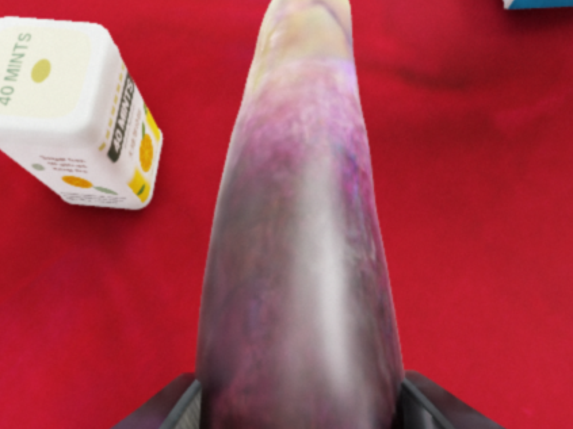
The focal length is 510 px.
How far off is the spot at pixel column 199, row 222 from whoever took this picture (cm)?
23.0 cm
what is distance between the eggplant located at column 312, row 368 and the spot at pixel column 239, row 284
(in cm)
2.1 cm
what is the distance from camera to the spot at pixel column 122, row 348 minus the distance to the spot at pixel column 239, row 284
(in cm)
11.4 cm
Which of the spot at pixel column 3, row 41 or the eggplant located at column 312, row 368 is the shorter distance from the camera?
The eggplant located at column 312, row 368
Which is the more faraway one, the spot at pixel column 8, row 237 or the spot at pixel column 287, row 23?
The spot at pixel column 8, row 237
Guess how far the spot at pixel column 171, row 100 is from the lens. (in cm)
24.8 cm
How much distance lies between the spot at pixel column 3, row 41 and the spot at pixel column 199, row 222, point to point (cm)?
10.5 cm
